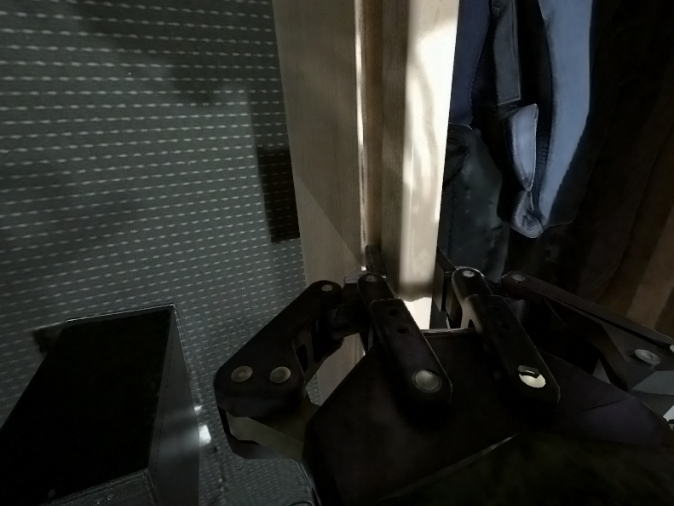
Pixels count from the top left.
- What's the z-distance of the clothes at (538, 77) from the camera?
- 21 centimeters.
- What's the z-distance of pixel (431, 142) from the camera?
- 11 centimeters.
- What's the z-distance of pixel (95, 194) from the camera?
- 70 centimeters.
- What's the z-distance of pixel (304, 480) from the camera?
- 144 centimeters.
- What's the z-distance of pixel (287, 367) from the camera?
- 8 centimeters.
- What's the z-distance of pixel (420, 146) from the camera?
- 11 centimeters.
